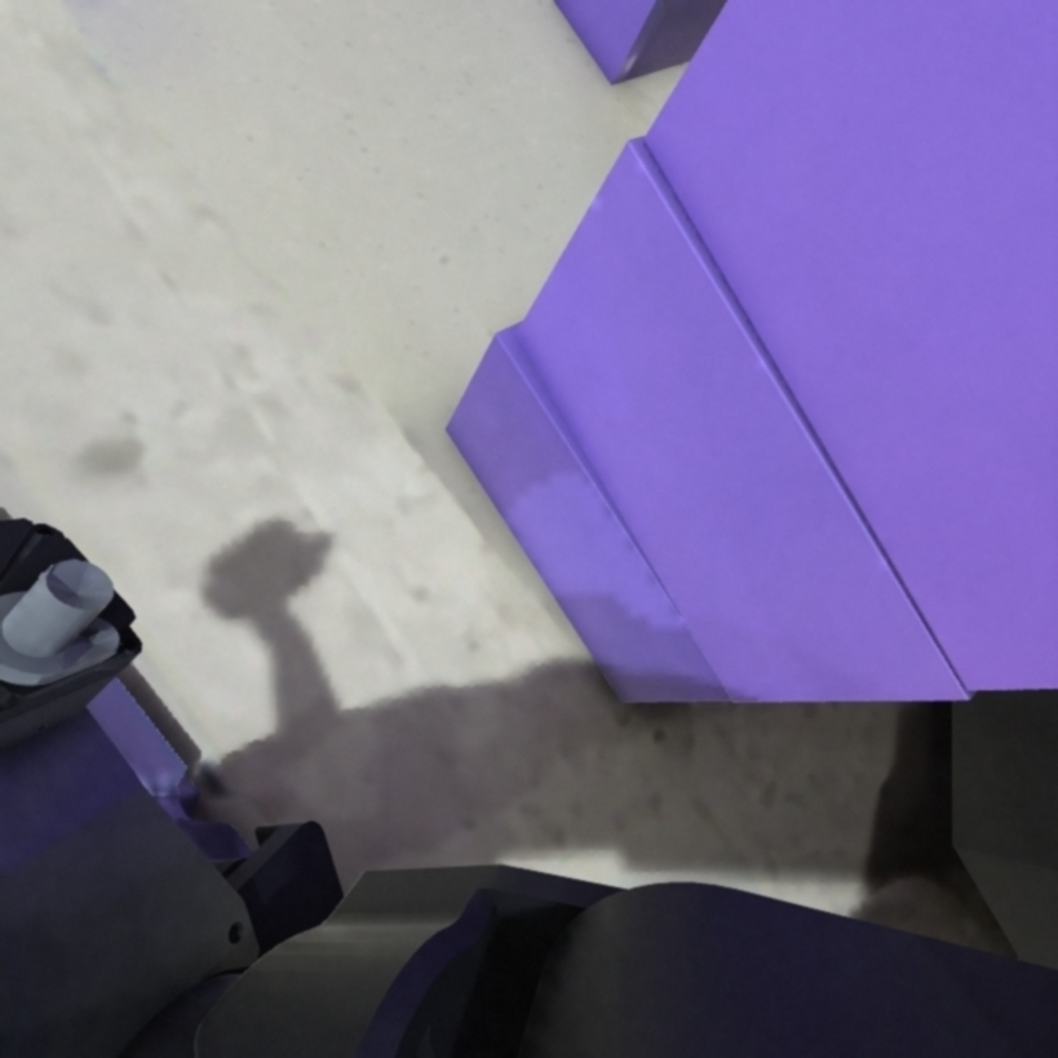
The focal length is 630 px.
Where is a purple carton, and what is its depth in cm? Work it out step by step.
Pixel: (610, 347)
Edge pixels: (575, 231), (857, 701)
Apparent size = √((857 - 575)² + (701 - 231)²) = 548 px
Physical size ≈ 13.4 cm
Distance = focal length · physical size / apparent size = 630 · 13.4 / 548 = 15.4 cm
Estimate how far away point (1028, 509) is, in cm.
10.1
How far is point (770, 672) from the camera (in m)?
0.172
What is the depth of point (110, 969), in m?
0.090
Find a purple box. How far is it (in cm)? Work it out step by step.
Pixel: (659, 667)
Edge pixels: (478, 366), (663, 701)
Apparent size = √((663 - 478)² + (701 - 366)²) = 383 px
Physical size ≈ 13.9 cm
Distance = focal length · physical size / apparent size = 630 · 13.9 / 383 = 22.9 cm
